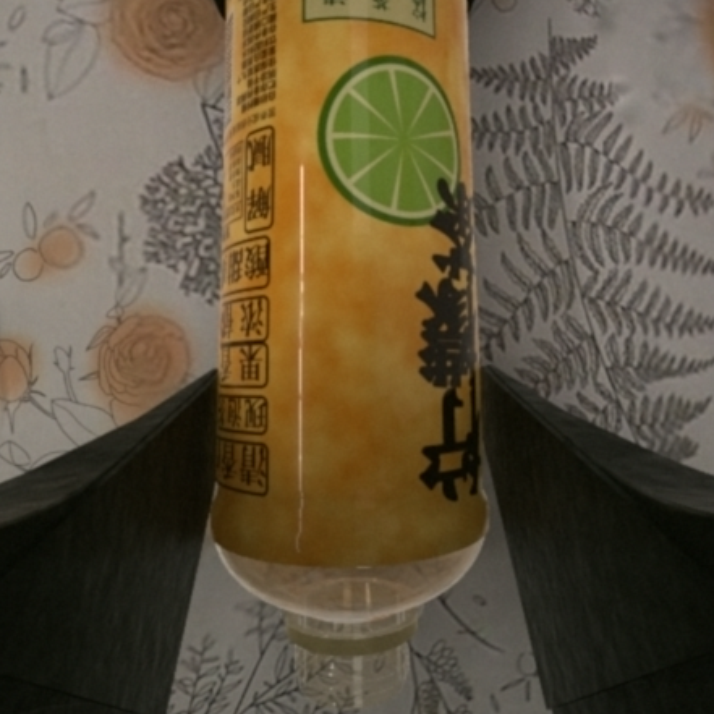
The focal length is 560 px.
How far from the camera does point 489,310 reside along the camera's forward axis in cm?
17.7

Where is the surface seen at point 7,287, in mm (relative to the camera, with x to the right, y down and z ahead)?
(-106, -22, 173)

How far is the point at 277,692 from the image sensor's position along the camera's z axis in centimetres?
17.7

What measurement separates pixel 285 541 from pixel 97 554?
3.6cm

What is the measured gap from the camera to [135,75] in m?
0.17

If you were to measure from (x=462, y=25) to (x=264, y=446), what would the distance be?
10.5 centimetres

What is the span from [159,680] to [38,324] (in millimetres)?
113

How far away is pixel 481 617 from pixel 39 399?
14.9cm

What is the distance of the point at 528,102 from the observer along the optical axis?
0.18 m

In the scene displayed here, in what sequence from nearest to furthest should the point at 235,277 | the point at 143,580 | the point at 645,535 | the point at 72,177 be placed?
1. the point at 645,535
2. the point at 143,580
3. the point at 235,277
4. the point at 72,177

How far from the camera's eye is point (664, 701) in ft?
0.23

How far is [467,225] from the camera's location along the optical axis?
123 mm

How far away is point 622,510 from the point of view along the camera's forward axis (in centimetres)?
7.2

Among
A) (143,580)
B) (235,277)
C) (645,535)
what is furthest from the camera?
(235,277)

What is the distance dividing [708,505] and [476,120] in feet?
0.49

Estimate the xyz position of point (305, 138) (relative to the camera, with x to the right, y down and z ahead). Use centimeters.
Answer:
(-1.0, -4.4, 10.9)

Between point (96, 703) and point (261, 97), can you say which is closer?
point (96, 703)

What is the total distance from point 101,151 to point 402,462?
0.452 feet

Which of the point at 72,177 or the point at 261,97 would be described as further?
the point at 72,177

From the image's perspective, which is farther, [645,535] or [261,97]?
[261,97]

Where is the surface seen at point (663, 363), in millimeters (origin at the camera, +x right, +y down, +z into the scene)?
(99, 2, 179)

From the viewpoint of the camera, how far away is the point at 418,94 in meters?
0.11

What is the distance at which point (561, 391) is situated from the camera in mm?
178
